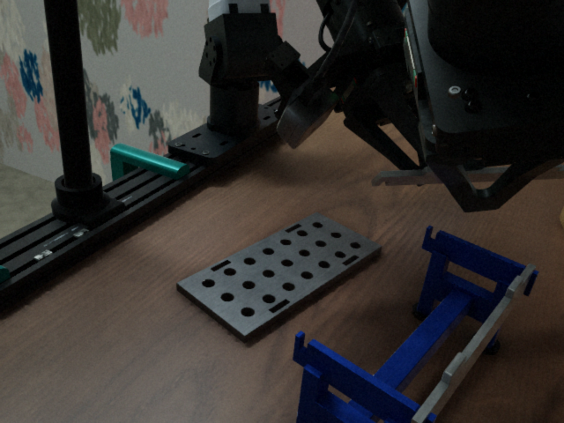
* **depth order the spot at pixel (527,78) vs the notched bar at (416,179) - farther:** the notched bar at (416,179)
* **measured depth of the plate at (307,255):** 0.495 m
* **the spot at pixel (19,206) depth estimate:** 1.917 m
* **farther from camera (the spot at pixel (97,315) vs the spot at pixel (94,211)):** the spot at pixel (94,211)
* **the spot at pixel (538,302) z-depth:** 0.464 m
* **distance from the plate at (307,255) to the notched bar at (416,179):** 0.146 m
